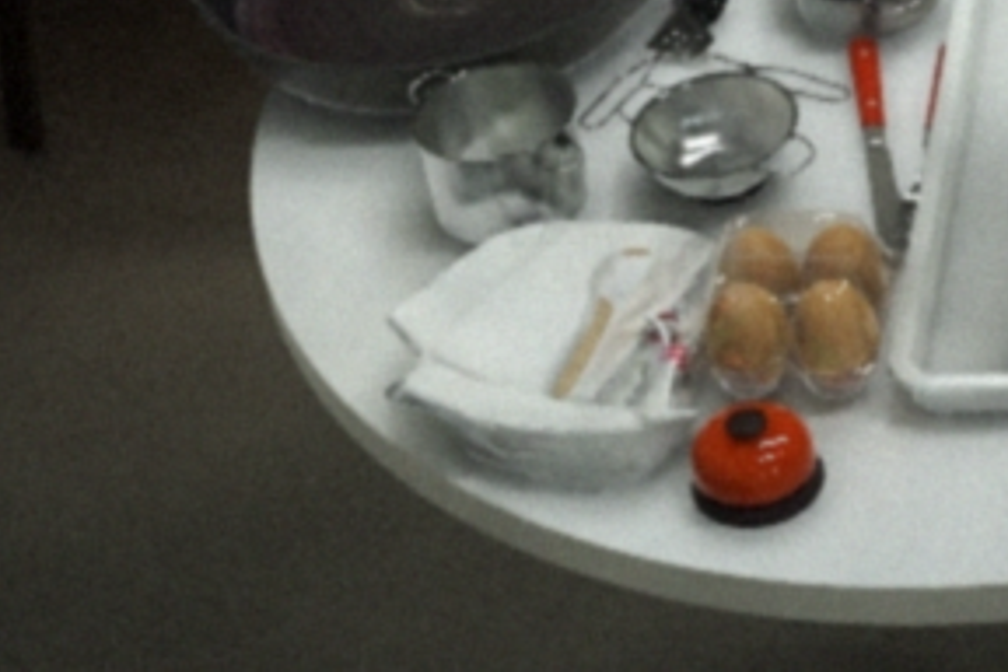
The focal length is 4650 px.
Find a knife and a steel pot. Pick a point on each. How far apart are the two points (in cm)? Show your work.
Knife: at (873, 106), depth ≈ 272.3 cm
Steel pot: at (477, 145), depth ≈ 273.1 cm
Difference in the image plane ≈ 23.4 cm
Depth difference = 273.1 - 272.3 = 0.8 cm
Distance = √(difference in the image plane² + depth difference²) = √(23.4² + 0.8²) = 23.4 cm
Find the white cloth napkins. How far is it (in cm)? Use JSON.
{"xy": [551, 278], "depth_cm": 260.1}
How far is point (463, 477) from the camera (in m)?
2.51
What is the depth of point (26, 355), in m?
3.81
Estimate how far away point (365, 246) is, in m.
2.69
